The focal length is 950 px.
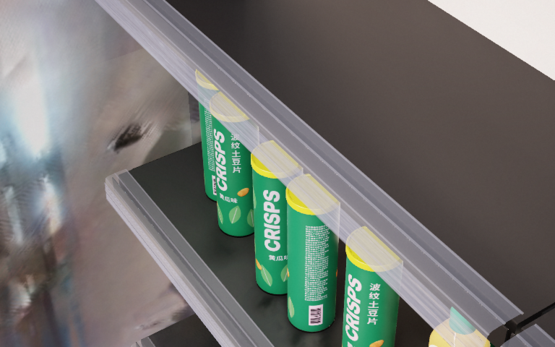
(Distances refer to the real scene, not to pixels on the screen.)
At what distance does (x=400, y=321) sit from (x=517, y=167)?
0.471 metres

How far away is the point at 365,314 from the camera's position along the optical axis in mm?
1147

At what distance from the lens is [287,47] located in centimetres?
108.4

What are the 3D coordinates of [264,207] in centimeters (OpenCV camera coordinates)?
(-1.7, 4.6, 126.6)

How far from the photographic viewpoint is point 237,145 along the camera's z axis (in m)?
1.348

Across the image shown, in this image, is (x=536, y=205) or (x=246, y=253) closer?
(x=536, y=205)

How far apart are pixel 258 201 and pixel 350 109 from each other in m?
0.315

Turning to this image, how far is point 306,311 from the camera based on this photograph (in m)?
1.288

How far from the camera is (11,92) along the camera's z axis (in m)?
1.468

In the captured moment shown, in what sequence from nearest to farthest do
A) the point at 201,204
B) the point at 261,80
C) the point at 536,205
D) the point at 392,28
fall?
1. the point at 536,205
2. the point at 261,80
3. the point at 392,28
4. the point at 201,204

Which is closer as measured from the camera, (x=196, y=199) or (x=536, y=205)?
(x=536, y=205)

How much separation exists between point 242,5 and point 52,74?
1.509 feet

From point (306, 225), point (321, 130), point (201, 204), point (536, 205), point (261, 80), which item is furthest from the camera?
point (201, 204)

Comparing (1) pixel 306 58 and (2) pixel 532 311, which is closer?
(2) pixel 532 311

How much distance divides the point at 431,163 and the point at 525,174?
0.089 metres

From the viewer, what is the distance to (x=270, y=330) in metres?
1.320

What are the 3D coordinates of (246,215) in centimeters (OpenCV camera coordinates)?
(-4.7, 6.4, 143.8)

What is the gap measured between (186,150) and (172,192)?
0.365ft

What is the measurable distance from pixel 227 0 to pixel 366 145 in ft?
1.076

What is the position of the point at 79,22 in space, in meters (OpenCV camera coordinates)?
(-0.308, -0.234, 1.469)

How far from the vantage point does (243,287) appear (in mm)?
1383

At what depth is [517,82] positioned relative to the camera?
3.362ft

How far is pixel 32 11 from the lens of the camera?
141.4 centimetres
